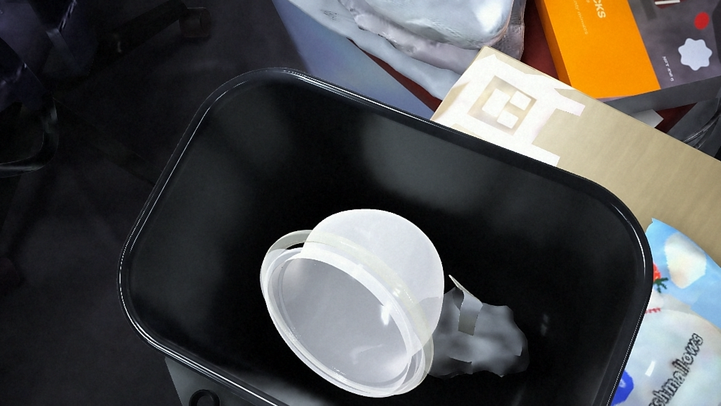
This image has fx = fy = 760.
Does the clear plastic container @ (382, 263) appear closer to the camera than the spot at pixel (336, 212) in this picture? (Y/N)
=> Y
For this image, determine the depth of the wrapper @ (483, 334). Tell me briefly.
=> The camera depth at the wrapper @ (483, 334) is 384mm.
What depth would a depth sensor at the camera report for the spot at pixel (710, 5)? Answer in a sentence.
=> The z-distance from the camera to the spot at pixel (710, 5) is 772mm.
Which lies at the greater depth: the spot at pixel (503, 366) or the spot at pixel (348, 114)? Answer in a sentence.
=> For the spot at pixel (503, 366) versus the spot at pixel (348, 114), the deeper object is the spot at pixel (503, 366).
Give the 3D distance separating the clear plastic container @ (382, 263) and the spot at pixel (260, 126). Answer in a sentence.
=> The segment joining the clear plastic container @ (382, 263) and the spot at pixel (260, 126) has a length of 84mm.
